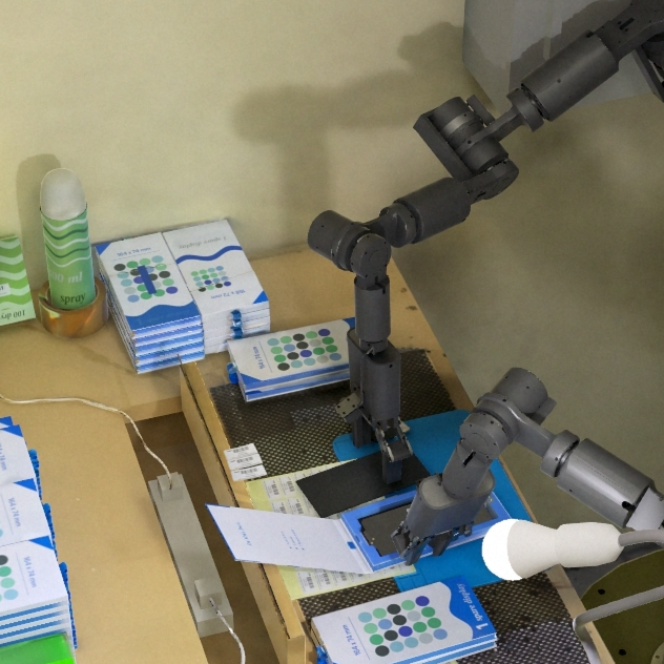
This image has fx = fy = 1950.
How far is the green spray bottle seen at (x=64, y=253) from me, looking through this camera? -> 284 cm
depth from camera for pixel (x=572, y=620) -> 250 cm
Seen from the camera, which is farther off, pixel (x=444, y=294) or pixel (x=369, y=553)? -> pixel (x=444, y=294)
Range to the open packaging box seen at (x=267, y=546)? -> 248 cm
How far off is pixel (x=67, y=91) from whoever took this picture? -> 280 cm
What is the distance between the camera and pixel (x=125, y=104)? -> 284 cm
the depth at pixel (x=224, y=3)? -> 278 cm
